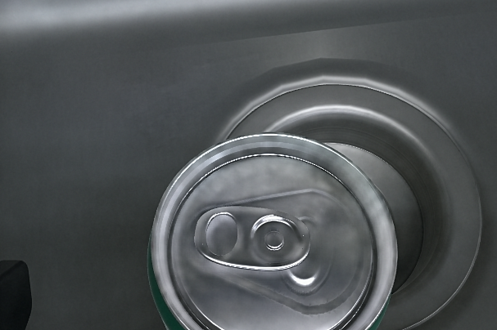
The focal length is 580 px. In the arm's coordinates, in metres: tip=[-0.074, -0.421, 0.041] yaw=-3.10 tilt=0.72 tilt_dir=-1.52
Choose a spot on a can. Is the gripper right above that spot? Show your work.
Can: at (278, 239)
Spot straight below the gripper: (264, 305)
Error right in the image ≈ 0.004 m
Error up in the image ≈ 0.014 m
Image right, in the arm's axes = (cos(yaw), sin(yaw)) = (cos(-3.10), sin(-3.10)) = (-0.999, -0.042)
Image up, in the arm's axes = (-sin(yaw), cos(yaw)) = (0.042, -0.999)
Move = error right × image right + error up × image up = 0.004 × (-0.999, -0.042) + 0.014 × (0.042, -0.999) = (-0.003, -0.014) m
Goal = tip + move = (-0.074, -0.421) + (-0.003, -0.014) = (-0.077, -0.435) m
Length of the move = √((-0.003)² + (-0.014)²) = 0.014 m
Lined up (within 0.02 m)? 0.014 < 0.02, so yes
